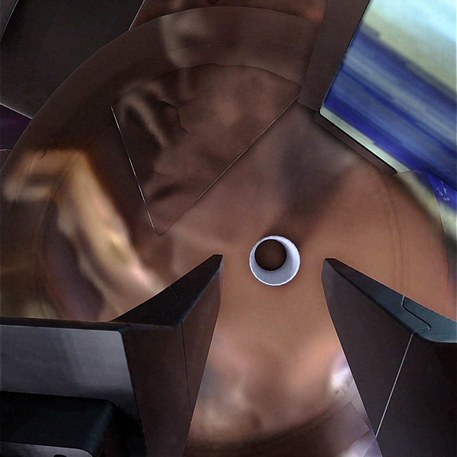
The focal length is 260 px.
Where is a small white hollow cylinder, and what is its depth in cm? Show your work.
Location: (280, 278)
Endpoints: (249, 260), (299, 260)
Size in pixels = 299 - 249 = 50 px
Actual size ≈ 2.2 cm
Distance from the camera = focal length · actual size / size in pixels = 260 · 2.2 / 50 = 11.4 cm
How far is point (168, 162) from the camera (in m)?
0.122
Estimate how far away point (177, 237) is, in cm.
13.0
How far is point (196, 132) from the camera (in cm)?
12.3
